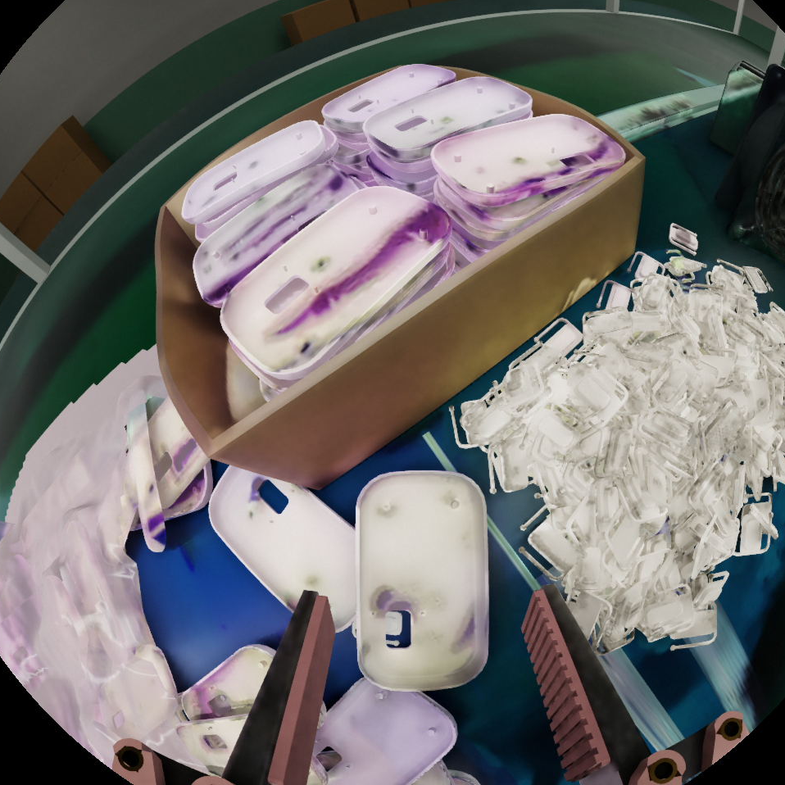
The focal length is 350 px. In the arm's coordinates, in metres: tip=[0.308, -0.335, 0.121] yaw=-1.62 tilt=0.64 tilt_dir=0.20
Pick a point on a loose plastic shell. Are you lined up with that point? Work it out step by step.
Loose plastic shell: pixel (403, 564)
Spot straight below the gripper: (439, 589)
Error right in the picture ≈ -0.013 m
Error up in the picture ≈ 0.010 m
Picture right, in the arm's axes = (cos(yaw), sin(yaw)) = (cos(-1.62), sin(-1.62)) = (-0.049, -0.999)
Picture up, in the arm's axes = (-sin(yaw), cos(yaw)) = (0.999, -0.049)
Move = error right × picture right + error up × picture up = -0.013 × (-0.049, -0.999) + 0.010 × (0.999, -0.049) = (0.011, 0.012) m
New position = tip + move = (0.308, -0.335) + (0.011, 0.012) = (0.319, -0.323) m
Length of the move = √(0.011² + 0.012²) = 0.016 m
Lined up (within 0.02 m)? 0.016 < 0.02, so yes
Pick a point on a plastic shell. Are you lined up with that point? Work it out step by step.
Plastic shell: pixel (492, 159)
Spot straight below the gripper: (439, 589)
Error right in the picture ≈ 0.035 m
Error up in the picture ≈ 0.165 m
Picture right, in the arm's axes = (cos(yaw), sin(yaw)) = (cos(-1.62), sin(-1.62)) = (-0.049, -0.999)
Picture up, in the arm's axes = (-sin(yaw), cos(yaw)) = (0.999, -0.049)
Move = error right × picture right + error up × picture up = 0.035 × (-0.049, -0.999) + 0.165 × (0.999, -0.049) = (0.163, -0.043) m
New position = tip + move = (0.308, -0.335) + (0.163, -0.043) = (0.471, -0.378) m
Length of the move = √(0.163² + (-0.043)²) = 0.169 m
Lined up (within 0.02 m)? 0.169 ≥ 0.02, so no
